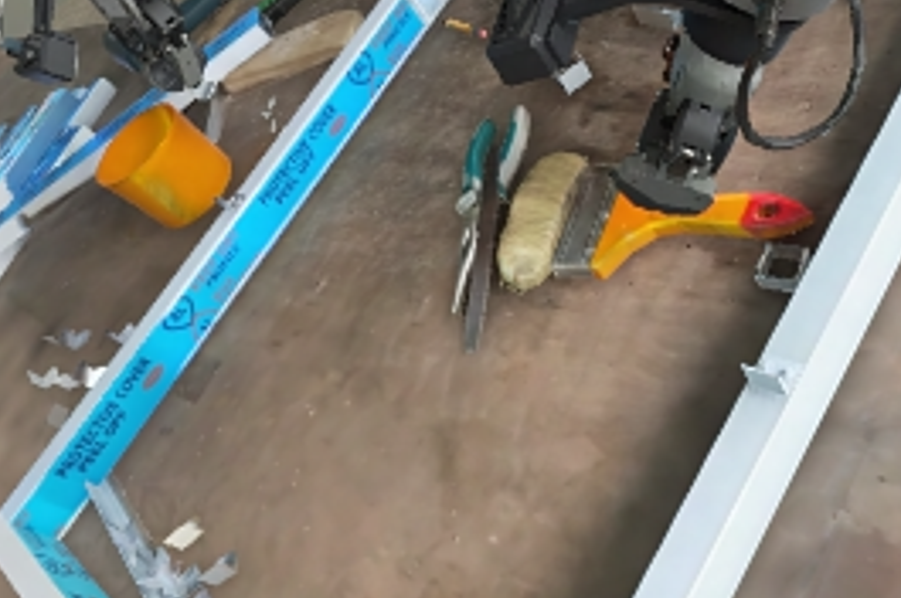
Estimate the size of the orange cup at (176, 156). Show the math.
Physical size: about 10.9 cm
Edges: (134, 203), (200, 130)
Size in the image = sqrt((200 - 134)^2 + (203 - 130)^2) = 98 px
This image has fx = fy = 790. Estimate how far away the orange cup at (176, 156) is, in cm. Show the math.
Depth = focal length * physical size / size in the image = 790 * 10.9 / 98 = 87.9 cm
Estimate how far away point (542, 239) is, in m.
0.586
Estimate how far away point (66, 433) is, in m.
0.720
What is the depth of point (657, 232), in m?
0.563
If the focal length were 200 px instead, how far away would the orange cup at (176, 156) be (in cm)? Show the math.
Depth = focal length * physical size / size in the image = 200 * 10.9 / 98 = 22.2 cm
